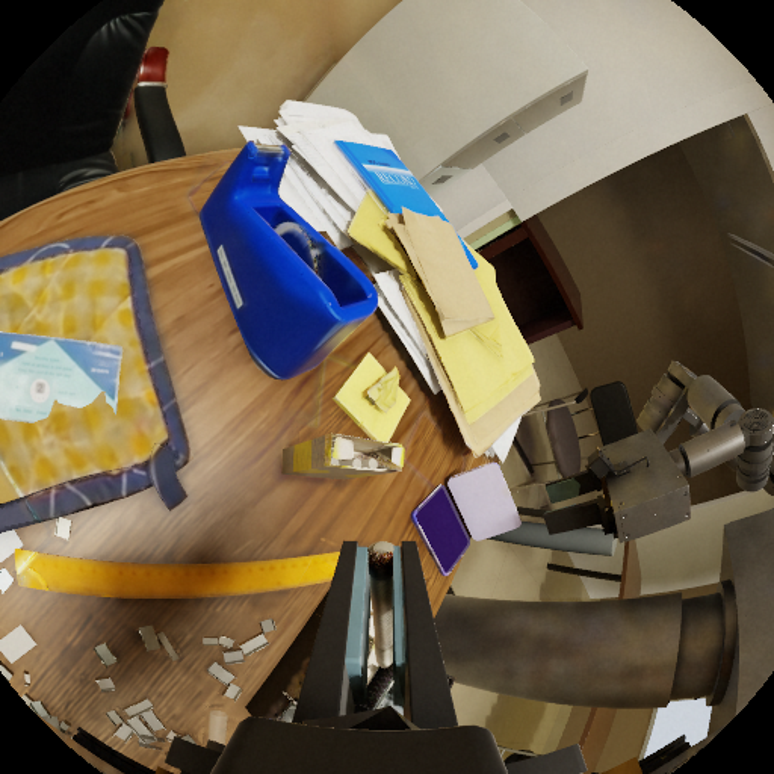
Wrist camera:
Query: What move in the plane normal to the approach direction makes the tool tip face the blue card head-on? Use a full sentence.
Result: In the wrist camera view, aligning the jaws with the blue card takes a move of 0.246 m to the left and 0.060 m up.
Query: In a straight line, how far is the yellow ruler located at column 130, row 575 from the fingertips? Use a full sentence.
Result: Right now, the yellow ruler is 0.196 m from the gripper tips.
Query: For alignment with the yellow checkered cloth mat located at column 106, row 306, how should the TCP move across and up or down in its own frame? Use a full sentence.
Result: The gripper is lined up with the yellow checkered cloth mat once it moves 0.212 m to the left and 0.092 m up.
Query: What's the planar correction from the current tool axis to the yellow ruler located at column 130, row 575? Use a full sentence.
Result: Aligning the claw with the yellow ruler located at column 130, row 575 in the gripper's frame takes 0.173 m to the left and 0.083 m down.
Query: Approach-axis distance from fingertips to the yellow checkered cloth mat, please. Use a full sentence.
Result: The yellow checkered cloth mat lies ahead of the gripper tips, along the gripper axis, by 0.121 m.
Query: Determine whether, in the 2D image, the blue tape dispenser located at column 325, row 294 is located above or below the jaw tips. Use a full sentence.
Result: In the 2D image, the blue tape dispenser located at column 325, row 294 is above the jaw tips.
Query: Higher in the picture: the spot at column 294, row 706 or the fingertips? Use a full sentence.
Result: The fingertips are higher in the picture.
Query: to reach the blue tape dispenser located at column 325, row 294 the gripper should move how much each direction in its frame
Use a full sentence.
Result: The move that takes the tool tip to the blue tape dispenser, in its own frame, is 0.040 m to the left, 0.085 m up and 0.156 m forward.
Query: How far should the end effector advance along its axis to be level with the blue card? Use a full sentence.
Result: The remaining forward travel before the fingers are even with the blue card is 0.054 m.
